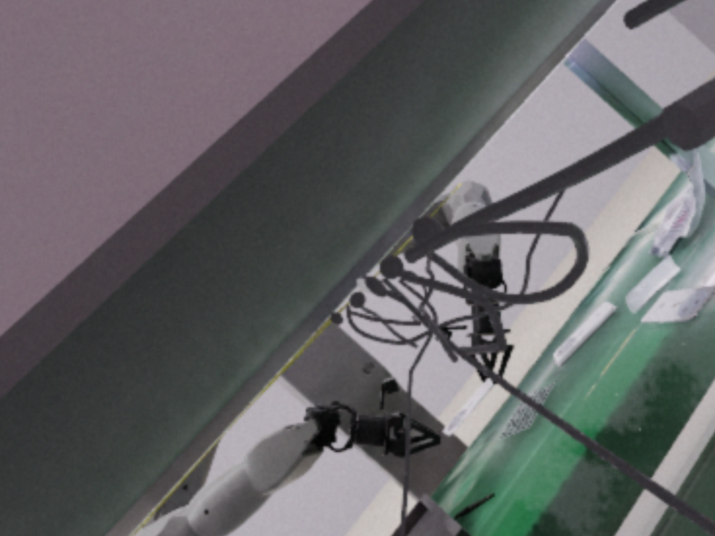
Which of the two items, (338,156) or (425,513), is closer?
(338,156)

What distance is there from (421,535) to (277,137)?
3.429ft

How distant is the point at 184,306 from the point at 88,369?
6.2 cm

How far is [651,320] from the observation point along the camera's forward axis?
0.959 meters

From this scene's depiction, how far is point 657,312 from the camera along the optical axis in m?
0.963

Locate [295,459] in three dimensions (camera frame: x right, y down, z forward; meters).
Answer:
(-0.106, 0.352, 1.060)

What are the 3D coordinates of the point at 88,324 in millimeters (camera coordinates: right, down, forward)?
(-97, 22, 223)

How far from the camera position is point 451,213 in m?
1.547

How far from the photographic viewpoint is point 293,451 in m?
1.064

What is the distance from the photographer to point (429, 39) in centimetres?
32.6

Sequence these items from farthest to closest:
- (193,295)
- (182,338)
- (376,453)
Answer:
(376,453) → (182,338) → (193,295)

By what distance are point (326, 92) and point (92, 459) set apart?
0.970 ft

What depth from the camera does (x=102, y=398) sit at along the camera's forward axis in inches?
12.21

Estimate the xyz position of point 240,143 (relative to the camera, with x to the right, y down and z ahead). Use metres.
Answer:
(-0.045, -0.048, 0.241)

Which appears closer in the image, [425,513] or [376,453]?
[425,513]

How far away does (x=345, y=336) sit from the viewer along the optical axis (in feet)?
4.775

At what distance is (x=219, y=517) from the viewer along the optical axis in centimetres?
110.2

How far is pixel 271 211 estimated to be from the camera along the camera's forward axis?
0.316 meters

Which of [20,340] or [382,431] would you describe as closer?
[20,340]

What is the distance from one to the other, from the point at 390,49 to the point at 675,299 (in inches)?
33.68

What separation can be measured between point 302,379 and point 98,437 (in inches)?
41.89

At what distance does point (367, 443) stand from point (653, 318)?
552 millimetres

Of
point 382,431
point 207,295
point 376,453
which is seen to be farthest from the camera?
point 376,453
